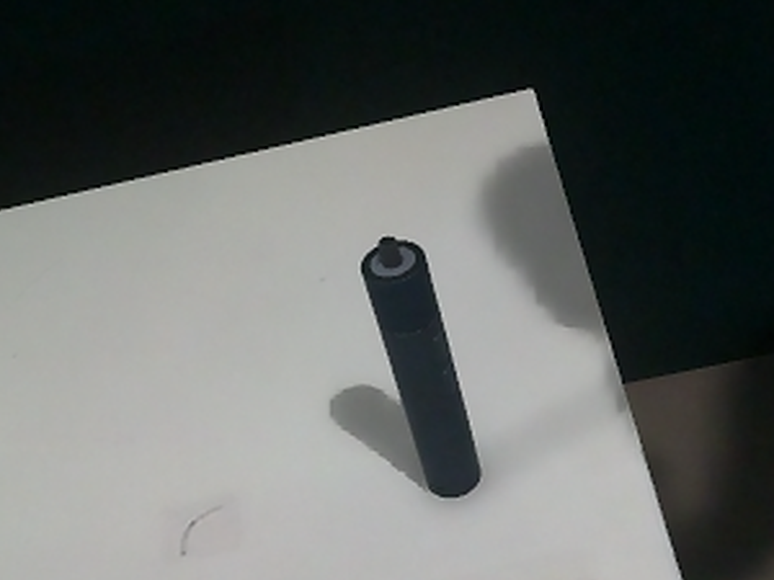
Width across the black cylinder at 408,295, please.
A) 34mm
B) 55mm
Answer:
A
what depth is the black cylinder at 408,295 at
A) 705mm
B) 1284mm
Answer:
A
